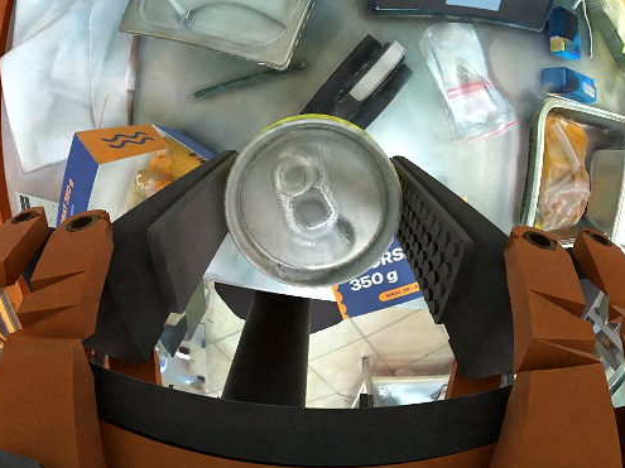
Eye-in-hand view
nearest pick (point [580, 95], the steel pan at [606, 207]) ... point [580, 95]
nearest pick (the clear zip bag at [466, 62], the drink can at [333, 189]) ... drink can
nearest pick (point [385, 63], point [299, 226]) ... point [299, 226]
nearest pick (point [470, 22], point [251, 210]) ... point [251, 210]
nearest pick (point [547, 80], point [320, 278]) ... point [320, 278]
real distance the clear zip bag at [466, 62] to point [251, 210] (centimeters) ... 31.2
